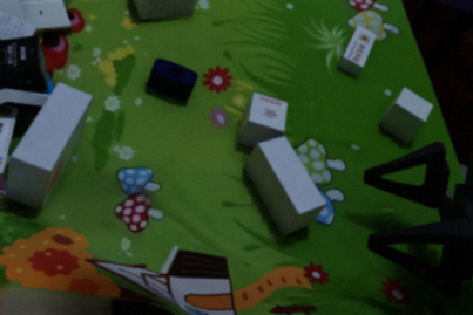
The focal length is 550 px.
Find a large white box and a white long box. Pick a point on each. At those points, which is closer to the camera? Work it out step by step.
Large white box: pixel (35, 170), depth: about 42.7 cm
White long box: pixel (296, 203), depth: about 50.3 cm
Compare the depths: 42.7 < 50.3
Answer: large white box
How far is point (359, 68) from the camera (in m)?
0.703
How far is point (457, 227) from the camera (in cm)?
42.3
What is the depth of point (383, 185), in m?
0.537
